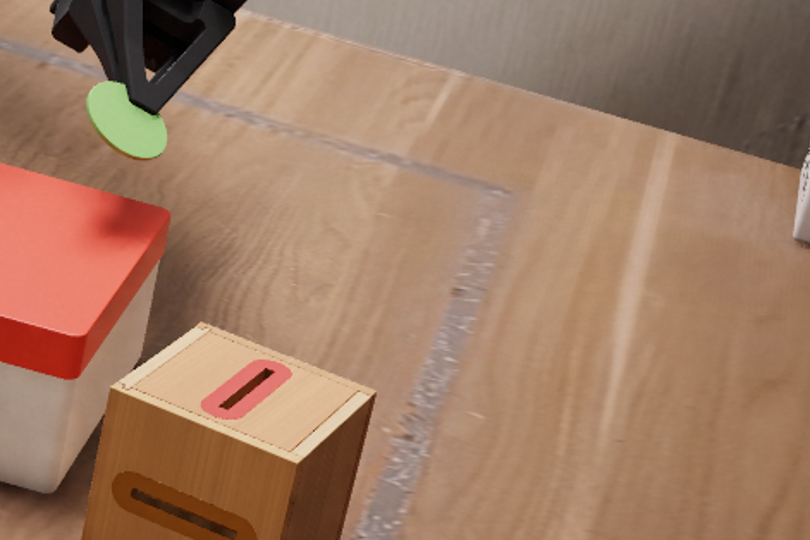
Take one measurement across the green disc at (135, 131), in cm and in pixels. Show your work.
True size ~ 4.4 cm
Endpoints: (89, 92), (161, 153)
Size in the image = sqrt((161 - 89)**2 + (153 - 92)**2) = 94 px
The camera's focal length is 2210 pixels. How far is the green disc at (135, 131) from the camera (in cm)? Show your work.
Distance = focal length * true size / size in the image = 2210 * 4.4 / 94 = 103.4 cm
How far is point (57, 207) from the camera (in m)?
1.048
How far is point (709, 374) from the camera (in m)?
1.247
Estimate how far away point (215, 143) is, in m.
1.388
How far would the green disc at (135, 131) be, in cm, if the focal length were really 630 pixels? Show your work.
Distance = focal length * true size / size in the image = 630 * 4.4 / 94 = 29.5 cm
